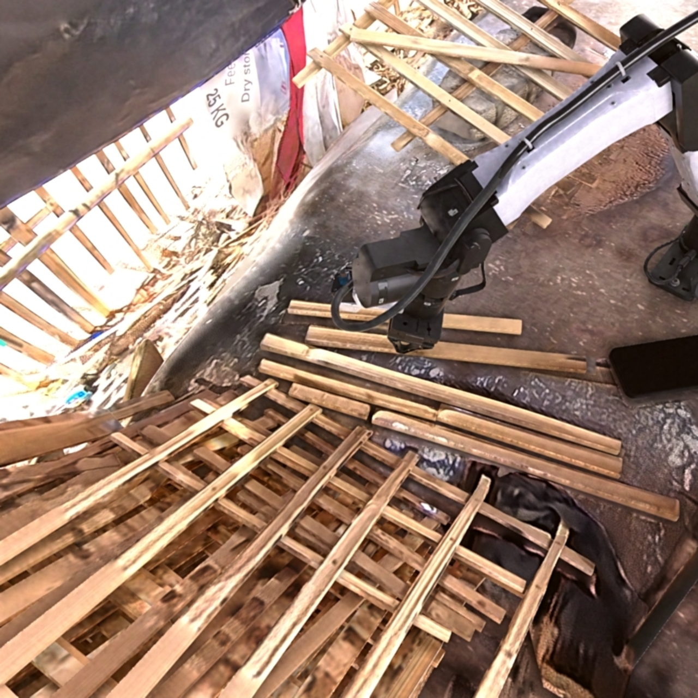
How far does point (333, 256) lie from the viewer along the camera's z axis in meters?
0.966

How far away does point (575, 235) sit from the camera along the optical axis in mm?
918

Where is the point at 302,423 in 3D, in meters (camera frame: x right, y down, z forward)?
(-0.063, 0.102, 0.777)

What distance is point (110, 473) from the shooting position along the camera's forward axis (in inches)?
24.71

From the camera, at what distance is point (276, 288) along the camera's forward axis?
95.2 cm

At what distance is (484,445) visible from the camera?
0.763m

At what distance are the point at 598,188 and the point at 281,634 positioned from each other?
850mm

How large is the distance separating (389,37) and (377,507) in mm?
821

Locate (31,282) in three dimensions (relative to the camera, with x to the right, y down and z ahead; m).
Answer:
(-0.850, -0.177, 1.511)

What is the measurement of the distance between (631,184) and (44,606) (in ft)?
3.277

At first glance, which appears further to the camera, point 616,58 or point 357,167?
point 357,167

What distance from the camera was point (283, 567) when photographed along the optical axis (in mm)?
571

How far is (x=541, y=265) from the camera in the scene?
899 mm

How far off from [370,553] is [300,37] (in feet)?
4.504

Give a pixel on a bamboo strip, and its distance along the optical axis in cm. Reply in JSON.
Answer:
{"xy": [614, 464], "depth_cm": 72.6}

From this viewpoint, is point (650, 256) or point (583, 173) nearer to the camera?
point (650, 256)

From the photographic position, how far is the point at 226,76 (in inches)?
56.64

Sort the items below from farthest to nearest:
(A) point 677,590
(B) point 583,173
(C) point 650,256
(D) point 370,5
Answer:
(D) point 370,5 > (B) point 583,173 > (C) point 650,256 > (A) point 677,590
